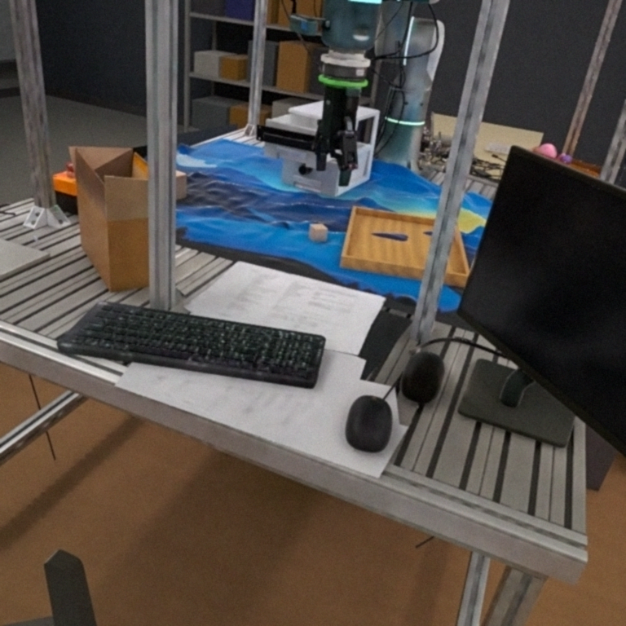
Of the two, the wooden tray wall at (356, 261) and the black keyboard, which one is farther back? Answer in a sentence. The wooden tray wall lies farther out.
Tell me the width of the computer mouse at (372, 412) in the real world. Tell me briefly. Looks like 2.3 inches.
